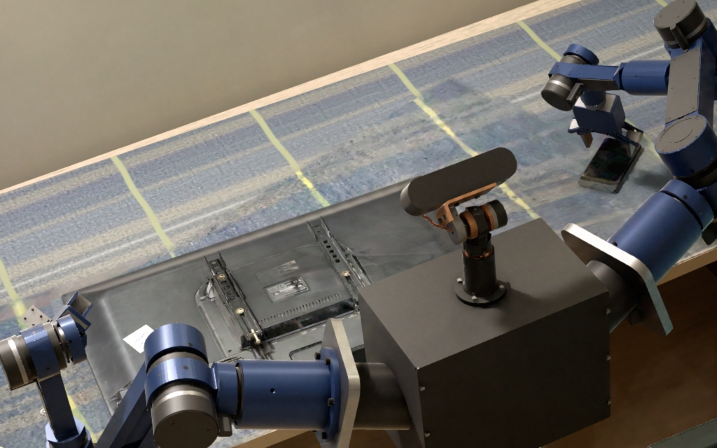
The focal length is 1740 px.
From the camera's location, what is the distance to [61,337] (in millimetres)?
2198

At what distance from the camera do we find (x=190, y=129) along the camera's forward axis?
364.0 cm

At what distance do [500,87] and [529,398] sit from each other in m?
1.381

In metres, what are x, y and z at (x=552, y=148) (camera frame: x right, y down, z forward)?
(0.386, -0.150, 3.461)

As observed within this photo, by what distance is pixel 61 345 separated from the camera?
222.7 centimetres

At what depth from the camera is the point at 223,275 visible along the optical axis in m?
3.123

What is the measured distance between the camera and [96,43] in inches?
136.20

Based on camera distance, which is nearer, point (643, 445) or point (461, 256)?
point (461, 256)

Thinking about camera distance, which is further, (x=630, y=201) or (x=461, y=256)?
(x=630, y=201)

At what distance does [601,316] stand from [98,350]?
1.105m

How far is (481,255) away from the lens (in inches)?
89.78

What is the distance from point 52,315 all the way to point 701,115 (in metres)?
1.330

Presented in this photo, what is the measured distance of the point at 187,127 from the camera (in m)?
3.647

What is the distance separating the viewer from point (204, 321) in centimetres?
309.6

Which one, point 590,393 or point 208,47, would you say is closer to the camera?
point 590,393

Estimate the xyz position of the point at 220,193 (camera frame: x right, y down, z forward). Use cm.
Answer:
(-27.4, -6.1, 345.8)

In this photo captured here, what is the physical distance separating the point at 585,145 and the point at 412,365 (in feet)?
3.949
